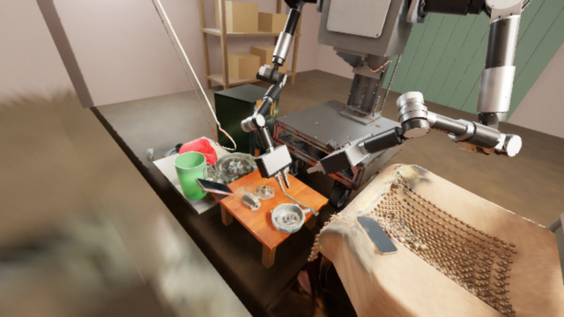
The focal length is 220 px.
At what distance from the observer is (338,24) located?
843 millimetres

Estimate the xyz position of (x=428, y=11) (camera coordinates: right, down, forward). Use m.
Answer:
(0.467, -0.470, 0.705)

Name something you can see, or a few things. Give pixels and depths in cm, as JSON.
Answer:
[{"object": "smartphone", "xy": [377, 232], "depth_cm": 57.0}, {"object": "grey round clutch cover", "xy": [276, 210], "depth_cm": 85.2}, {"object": "green plastic container", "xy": [187, 173], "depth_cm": 88.0}, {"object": "grey round plate", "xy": [260, 192], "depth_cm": 95.9}]

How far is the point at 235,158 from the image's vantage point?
1208mm

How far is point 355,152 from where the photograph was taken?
550 mm

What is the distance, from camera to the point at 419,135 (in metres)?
0.478

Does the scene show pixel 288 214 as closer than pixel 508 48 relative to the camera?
No

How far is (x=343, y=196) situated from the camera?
1.095 m

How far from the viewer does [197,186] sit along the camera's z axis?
3.076 ft

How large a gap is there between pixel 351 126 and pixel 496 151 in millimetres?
584

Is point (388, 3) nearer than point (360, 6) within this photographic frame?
Yes

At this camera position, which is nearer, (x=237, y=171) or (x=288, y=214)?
(x=288, y=214)

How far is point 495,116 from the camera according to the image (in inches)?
23.77

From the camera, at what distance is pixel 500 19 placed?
55.8 cm

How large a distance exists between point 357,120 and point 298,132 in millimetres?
352

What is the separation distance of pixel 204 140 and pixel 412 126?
3.279 feet

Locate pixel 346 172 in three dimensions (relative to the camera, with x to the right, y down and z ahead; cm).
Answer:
(29.2, 6.2, 100.0)

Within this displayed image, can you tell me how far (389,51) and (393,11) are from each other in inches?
4.78
